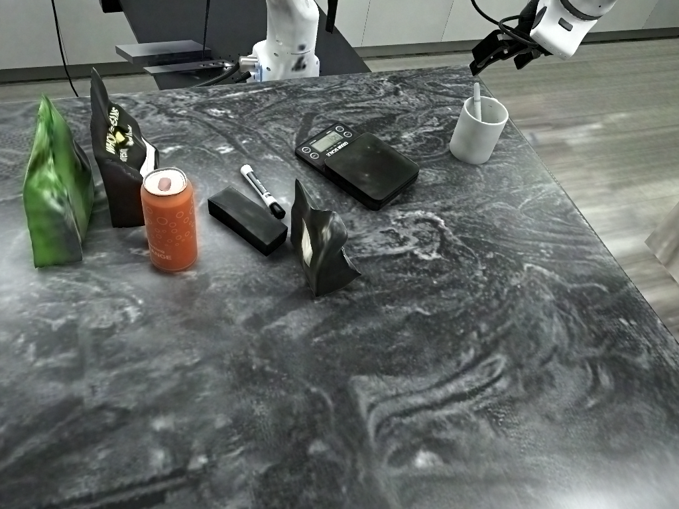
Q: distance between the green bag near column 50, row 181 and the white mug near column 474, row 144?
About 693 mm.
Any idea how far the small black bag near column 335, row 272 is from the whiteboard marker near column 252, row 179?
About 254 mm.
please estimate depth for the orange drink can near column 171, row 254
About 804 mm.
